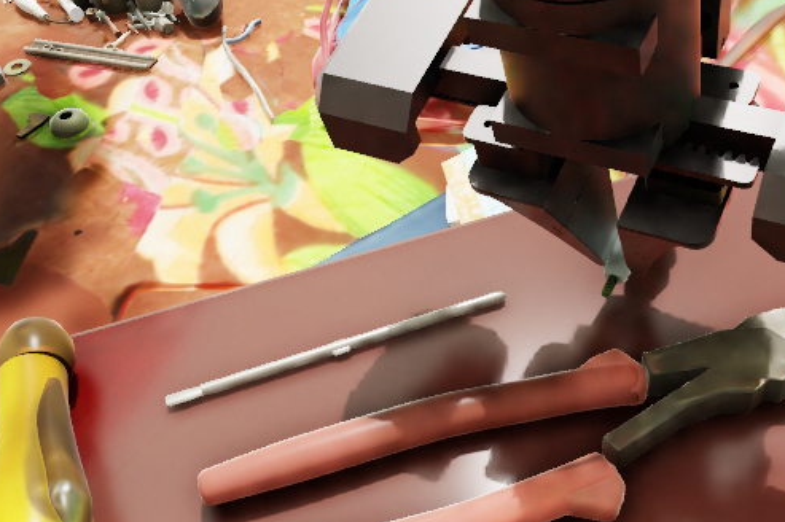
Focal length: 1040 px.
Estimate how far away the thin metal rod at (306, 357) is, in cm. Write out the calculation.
Real size ≈ 13.3 cm
Endpoints: (165, 403), (504, 294)
Size in the image = √((504 - 165)² + (403 - 294)²) = 356 px
Depth = focal length · real size / size in the image = 1040 · 13.3 / 356 = 38.9 cm
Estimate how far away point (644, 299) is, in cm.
39.9
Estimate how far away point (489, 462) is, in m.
0.355
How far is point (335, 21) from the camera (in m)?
0.695
